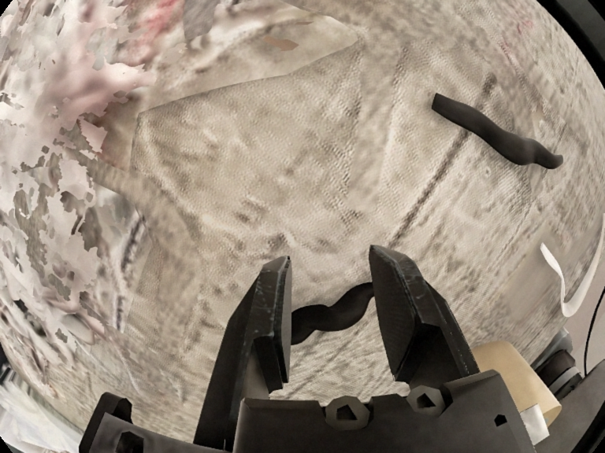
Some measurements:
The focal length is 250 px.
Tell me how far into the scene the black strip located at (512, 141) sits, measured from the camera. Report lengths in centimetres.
9.1 cm
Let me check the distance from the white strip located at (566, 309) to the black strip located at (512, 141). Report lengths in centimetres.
17.4 cm
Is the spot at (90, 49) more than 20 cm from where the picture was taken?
no
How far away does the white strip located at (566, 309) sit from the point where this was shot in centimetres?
12.6 cm
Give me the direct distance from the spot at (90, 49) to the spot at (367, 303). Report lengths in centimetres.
20.8 cm
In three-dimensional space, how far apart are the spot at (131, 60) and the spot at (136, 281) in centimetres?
12.0 cm
